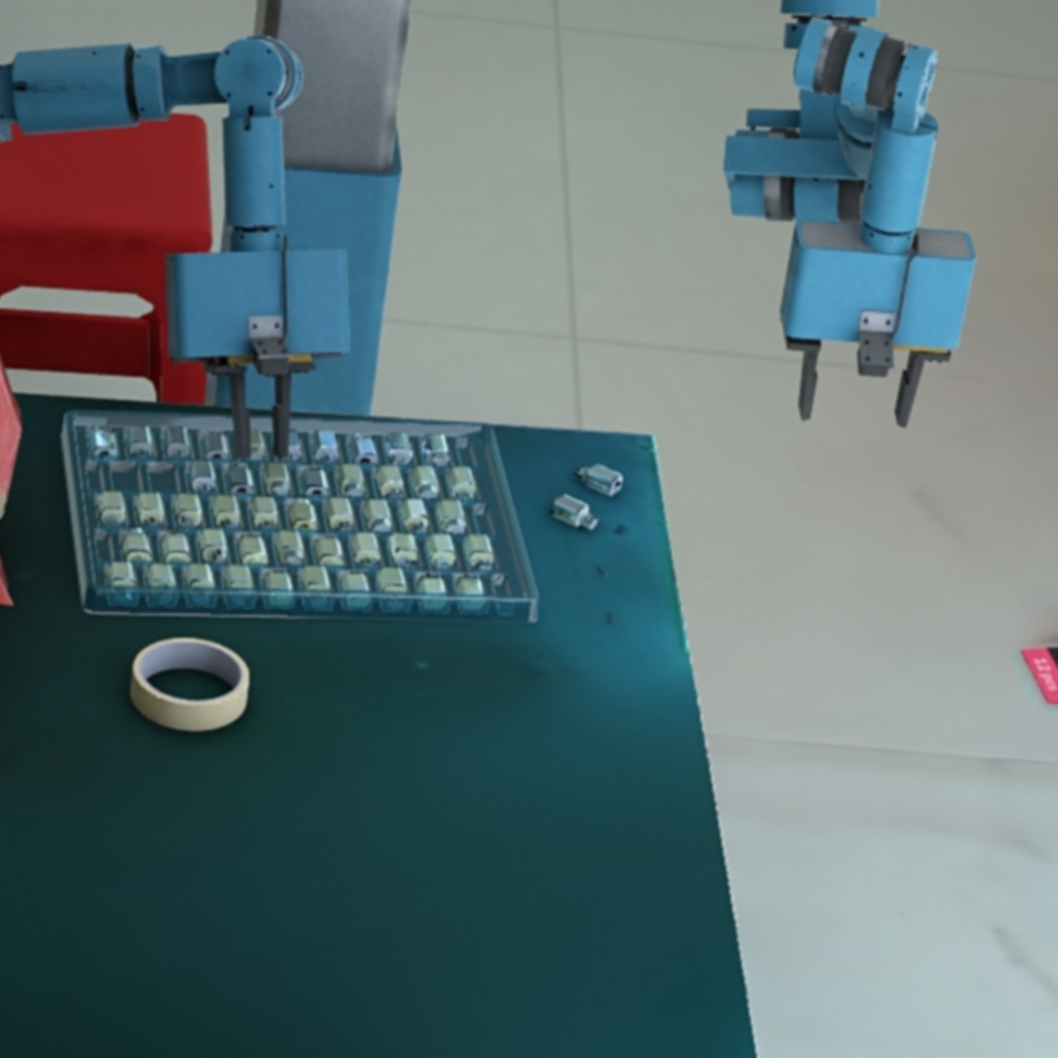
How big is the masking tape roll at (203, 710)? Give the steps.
Real size ≈ 8.8 cm
Edges: (131, 677), (247, 690)
Size in the image = √((247 - 131)² + (690 - 677)²) = 117 px
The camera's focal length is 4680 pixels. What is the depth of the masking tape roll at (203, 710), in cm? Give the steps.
Depth = focal length · real size / size in the image = 4680 · 8.8 / 117 = 352.0 cm
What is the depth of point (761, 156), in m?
3.889
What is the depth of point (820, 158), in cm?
388.1
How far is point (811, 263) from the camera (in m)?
3.692
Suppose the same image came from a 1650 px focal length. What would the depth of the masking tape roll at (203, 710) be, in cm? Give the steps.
Depth = focal length · real size / size in the image = 1650 · 8.8 / 117 = 124.1 cm
